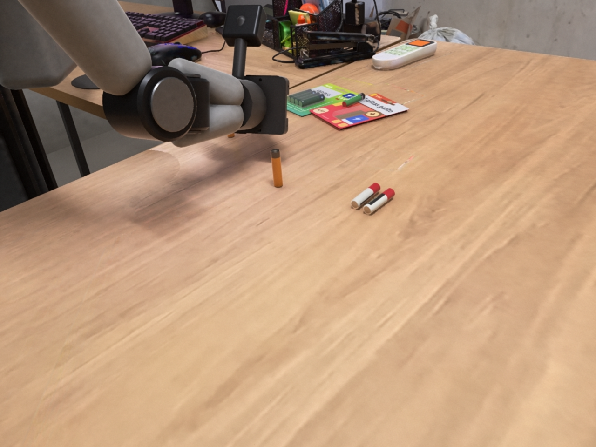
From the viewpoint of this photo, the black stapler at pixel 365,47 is 962 millimeters away.
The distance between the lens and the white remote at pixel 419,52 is 931 millimeters.
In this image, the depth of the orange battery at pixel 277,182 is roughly 567 millimeters.
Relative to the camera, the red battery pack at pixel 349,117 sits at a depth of 721 millimeters.
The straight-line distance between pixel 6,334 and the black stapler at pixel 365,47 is 787 millimeters.
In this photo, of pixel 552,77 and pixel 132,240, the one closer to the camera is pixel 132,240.
